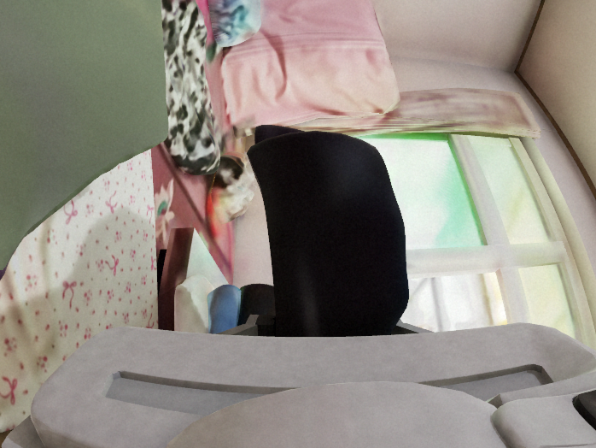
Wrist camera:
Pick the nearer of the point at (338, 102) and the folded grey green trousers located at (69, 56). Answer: The folded grey green trousers located at (69, 56)
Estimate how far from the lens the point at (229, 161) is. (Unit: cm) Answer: 104.5 cm
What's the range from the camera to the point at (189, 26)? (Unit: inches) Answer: 26.0 in
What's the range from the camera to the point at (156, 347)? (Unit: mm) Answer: 105 mm
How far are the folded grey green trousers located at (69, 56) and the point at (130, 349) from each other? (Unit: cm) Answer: 16.8 cm
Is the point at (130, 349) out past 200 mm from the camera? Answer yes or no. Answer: No
